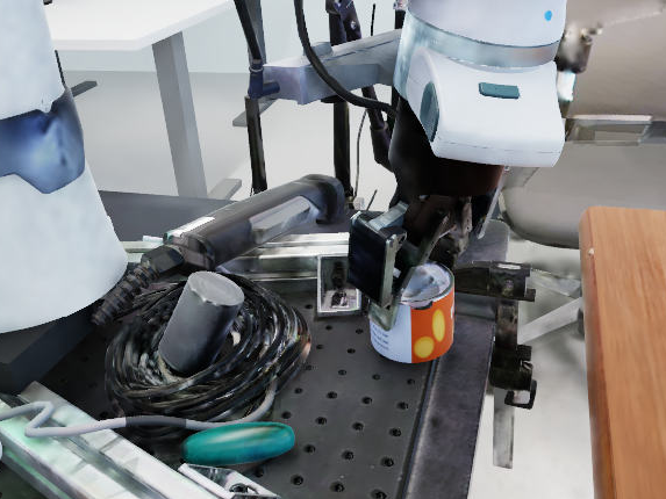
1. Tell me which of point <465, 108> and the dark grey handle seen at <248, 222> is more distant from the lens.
The dark grey handle seen at <248, 222>
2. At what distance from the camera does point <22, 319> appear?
Around 454 millimeters
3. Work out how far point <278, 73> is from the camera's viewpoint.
Around 392 millimeters
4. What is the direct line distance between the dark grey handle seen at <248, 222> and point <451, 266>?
Around 173 millimeters
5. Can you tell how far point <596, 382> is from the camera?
Around 422 millimeters
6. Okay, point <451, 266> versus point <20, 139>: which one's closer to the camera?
Point <20, 139>
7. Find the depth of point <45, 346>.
Around 452 millimeters
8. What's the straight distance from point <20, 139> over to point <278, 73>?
Around 168 millimeters
